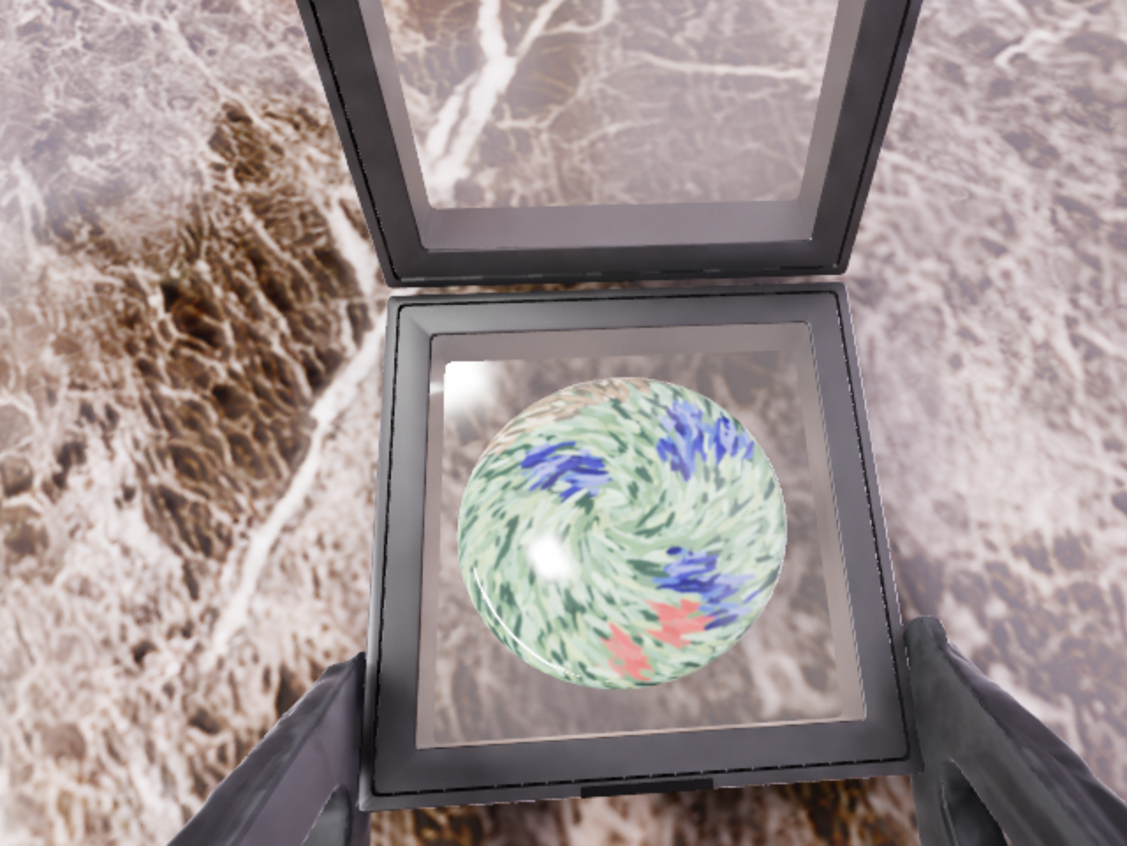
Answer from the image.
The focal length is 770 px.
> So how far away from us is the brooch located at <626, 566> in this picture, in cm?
It's 9.7 cm away.
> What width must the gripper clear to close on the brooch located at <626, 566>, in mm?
That'd be about 43 mm.
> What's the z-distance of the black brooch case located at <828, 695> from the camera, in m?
Somewhere near 0.098 m.
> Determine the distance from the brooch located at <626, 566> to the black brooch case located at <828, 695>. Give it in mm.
About 31 mm, straight-line.
